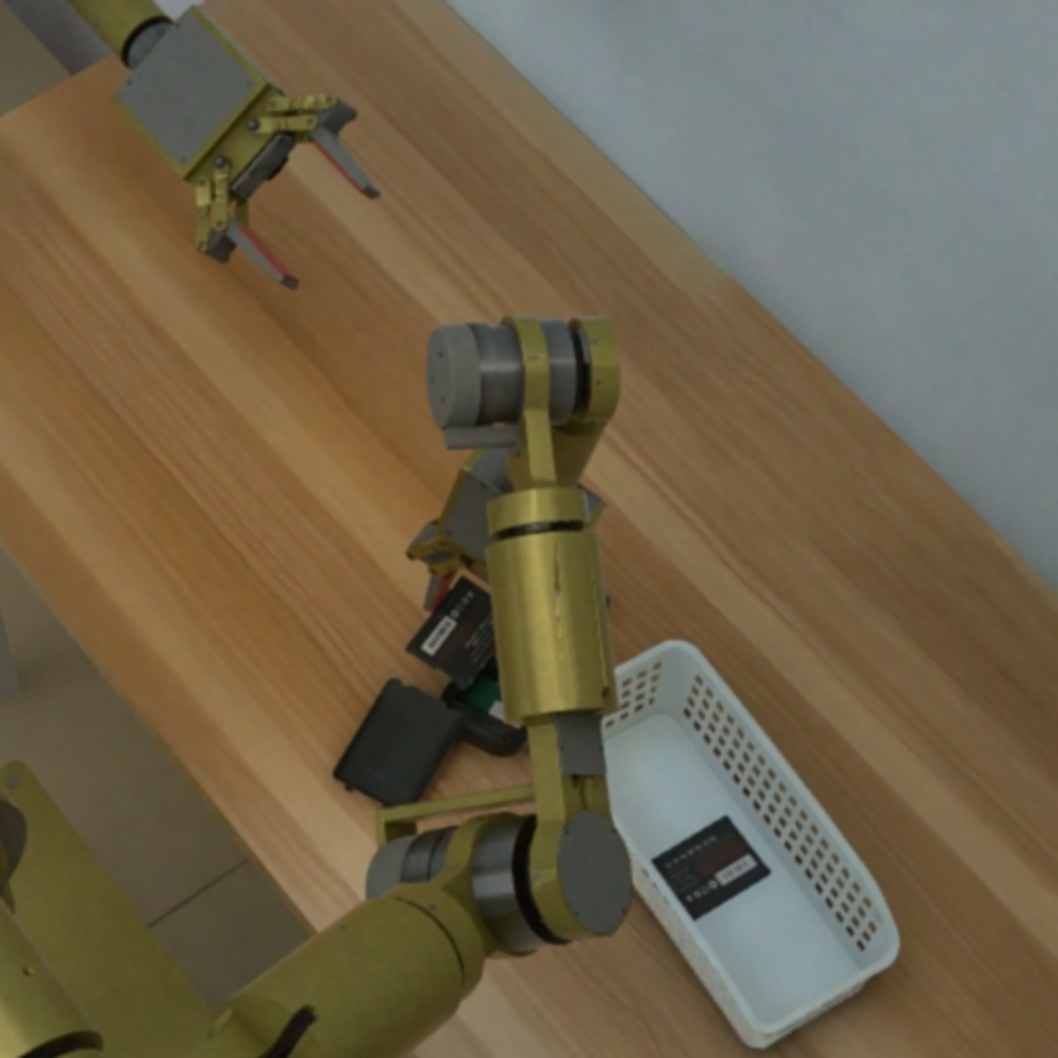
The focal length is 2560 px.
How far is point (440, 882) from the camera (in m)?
1.459
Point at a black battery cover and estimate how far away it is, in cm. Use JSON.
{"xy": [399, 759], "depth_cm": 182.6}
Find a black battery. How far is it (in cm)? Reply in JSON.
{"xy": [446, 646], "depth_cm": 182.9}
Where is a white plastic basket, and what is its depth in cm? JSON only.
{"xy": [742, 950], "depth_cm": 176.1}
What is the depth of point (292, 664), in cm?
188.7
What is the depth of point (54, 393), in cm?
201.5
